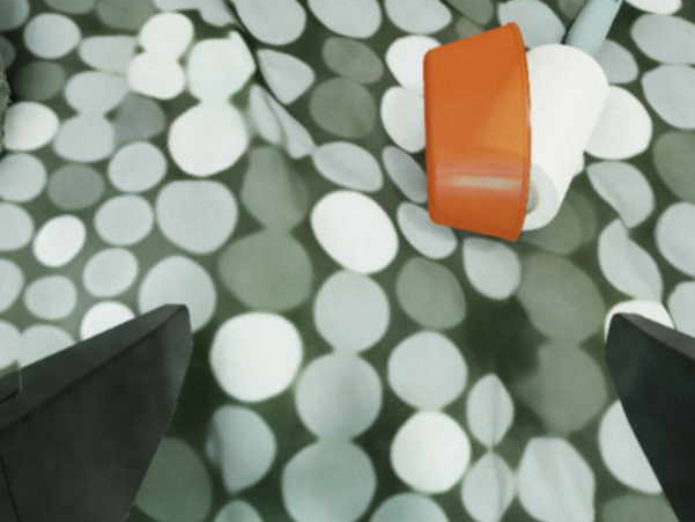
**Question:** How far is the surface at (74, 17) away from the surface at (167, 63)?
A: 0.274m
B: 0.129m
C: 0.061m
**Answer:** C

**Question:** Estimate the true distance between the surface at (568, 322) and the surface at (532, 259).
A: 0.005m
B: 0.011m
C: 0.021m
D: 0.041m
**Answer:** D

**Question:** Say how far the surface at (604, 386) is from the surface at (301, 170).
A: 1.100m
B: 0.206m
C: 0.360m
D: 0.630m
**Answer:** B

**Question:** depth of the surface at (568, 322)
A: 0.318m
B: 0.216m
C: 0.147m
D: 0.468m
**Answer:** A

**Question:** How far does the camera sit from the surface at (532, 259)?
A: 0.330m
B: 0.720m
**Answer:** A

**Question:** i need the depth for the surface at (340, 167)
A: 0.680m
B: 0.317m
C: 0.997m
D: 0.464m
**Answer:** B

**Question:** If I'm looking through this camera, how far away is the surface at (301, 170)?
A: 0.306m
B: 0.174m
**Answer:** A

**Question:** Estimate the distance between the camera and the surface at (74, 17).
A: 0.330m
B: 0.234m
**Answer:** A

